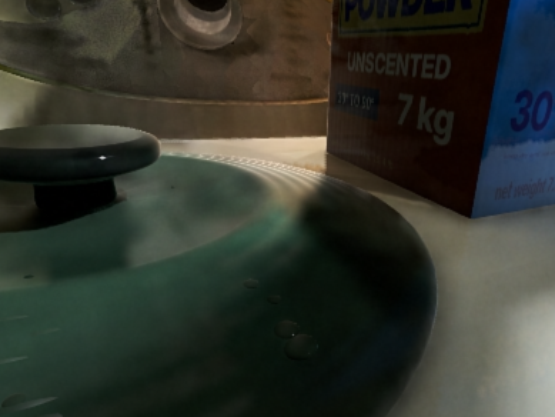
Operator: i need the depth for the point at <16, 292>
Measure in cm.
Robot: 9.1 centimeters
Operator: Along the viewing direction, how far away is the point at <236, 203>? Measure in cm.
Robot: 15.0 centimeters
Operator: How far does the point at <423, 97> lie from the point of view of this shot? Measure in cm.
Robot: 19.5 centimeters
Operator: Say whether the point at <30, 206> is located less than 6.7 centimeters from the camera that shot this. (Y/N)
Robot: N
